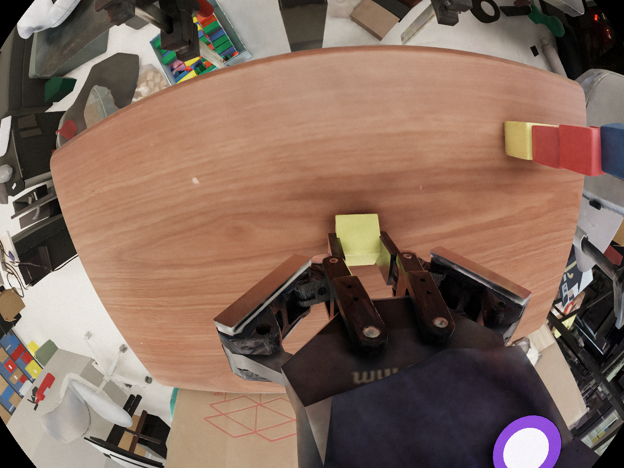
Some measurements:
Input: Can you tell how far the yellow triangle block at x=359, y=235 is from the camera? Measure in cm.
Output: ~16.1 cm.
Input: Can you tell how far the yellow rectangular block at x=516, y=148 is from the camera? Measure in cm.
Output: ~14.2 cm.
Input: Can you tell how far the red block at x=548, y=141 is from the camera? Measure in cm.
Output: ~10.8 cm.
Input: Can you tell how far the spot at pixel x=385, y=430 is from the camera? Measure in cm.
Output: ~3.5 cm.
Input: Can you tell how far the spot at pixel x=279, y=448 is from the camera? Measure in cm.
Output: ~22.7 cm.
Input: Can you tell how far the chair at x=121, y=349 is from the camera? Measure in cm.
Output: ~127.9 cm.
